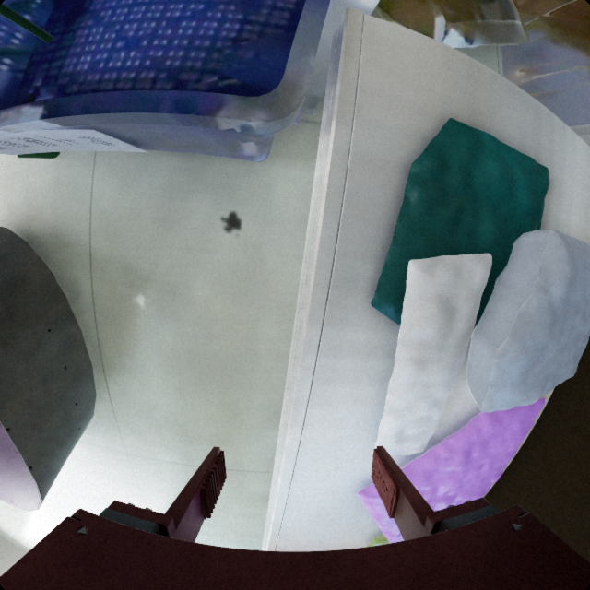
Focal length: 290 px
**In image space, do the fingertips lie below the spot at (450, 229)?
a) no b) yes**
b

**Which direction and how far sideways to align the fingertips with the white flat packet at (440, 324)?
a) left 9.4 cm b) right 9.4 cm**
b

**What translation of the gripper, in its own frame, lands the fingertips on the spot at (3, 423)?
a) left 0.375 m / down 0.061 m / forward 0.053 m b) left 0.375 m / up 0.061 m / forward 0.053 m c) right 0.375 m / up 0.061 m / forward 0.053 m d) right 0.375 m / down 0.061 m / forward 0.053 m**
a

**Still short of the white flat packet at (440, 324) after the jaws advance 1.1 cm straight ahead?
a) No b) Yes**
b

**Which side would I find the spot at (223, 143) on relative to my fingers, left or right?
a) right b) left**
b

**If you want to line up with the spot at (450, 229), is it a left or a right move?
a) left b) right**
b

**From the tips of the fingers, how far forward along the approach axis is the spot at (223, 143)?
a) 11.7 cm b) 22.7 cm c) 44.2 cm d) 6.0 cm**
a

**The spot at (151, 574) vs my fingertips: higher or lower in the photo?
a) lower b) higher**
a

